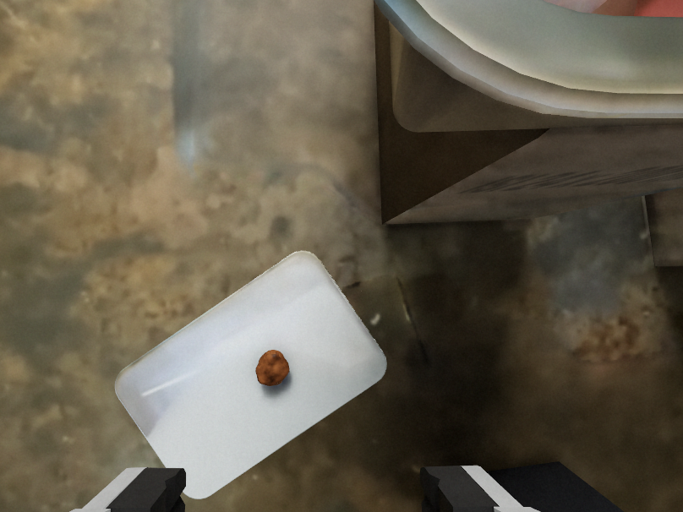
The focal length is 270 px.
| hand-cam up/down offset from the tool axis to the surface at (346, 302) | up: 5.1 cm |
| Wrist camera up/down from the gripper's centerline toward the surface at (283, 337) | up |
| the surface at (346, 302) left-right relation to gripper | right |
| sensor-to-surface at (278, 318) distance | 21.8 cm |
